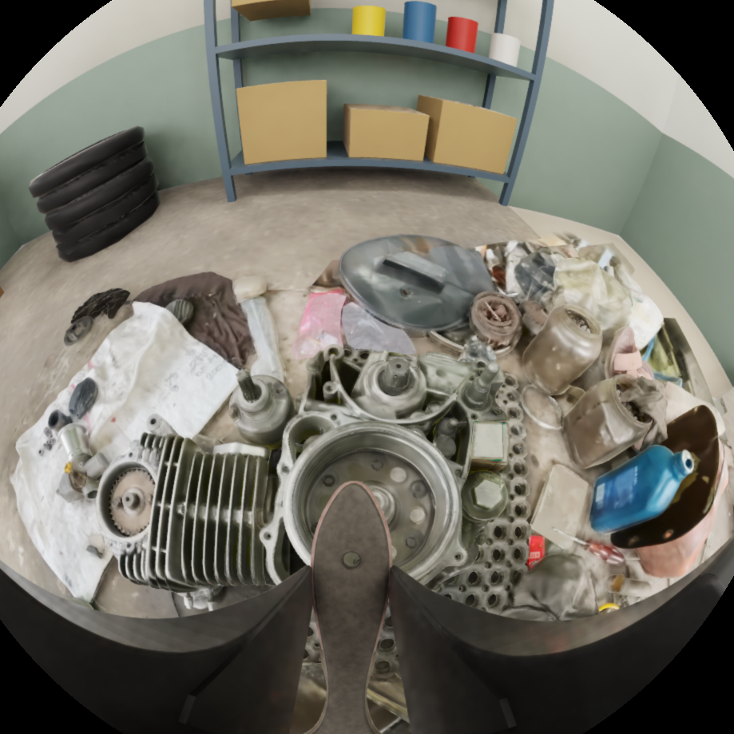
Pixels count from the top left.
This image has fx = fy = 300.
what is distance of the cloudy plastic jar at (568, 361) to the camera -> Roughly 48.6 cm.
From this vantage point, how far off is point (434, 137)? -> Roughly 97.7 cm.
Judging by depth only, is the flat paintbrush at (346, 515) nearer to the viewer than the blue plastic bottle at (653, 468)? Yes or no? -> Yes.
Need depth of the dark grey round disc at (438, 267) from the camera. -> Roughly 63.0 cm.
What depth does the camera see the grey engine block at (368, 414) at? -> Roughly 25.2 cm.
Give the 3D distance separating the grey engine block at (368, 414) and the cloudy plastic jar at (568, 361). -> Roughly 45.2 cm.
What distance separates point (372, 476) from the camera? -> Roughly 20.5 cm.
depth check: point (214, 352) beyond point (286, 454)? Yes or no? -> Yes.
